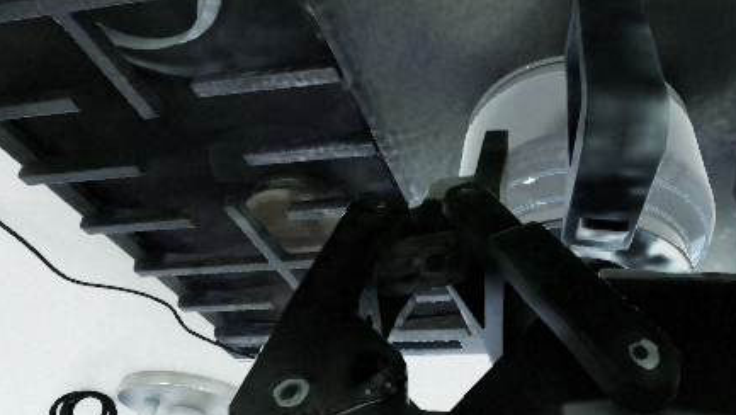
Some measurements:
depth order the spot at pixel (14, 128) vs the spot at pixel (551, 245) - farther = the spot at pixel (14, 128)
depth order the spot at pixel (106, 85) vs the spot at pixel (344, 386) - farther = the spot at pixel (106, 85)
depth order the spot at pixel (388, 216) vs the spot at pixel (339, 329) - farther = the spot at pixel (388, 216)
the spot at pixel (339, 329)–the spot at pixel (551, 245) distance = 1.5 inches
